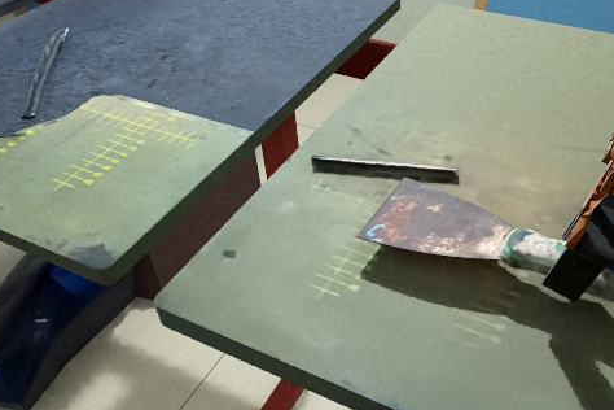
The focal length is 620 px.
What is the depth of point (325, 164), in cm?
50.1
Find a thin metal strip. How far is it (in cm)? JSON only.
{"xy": [338, 162], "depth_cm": 49.8}
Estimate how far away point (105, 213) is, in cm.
46.9
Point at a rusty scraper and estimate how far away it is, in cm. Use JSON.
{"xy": [415, 206], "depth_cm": 43.0}
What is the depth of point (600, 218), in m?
0.304
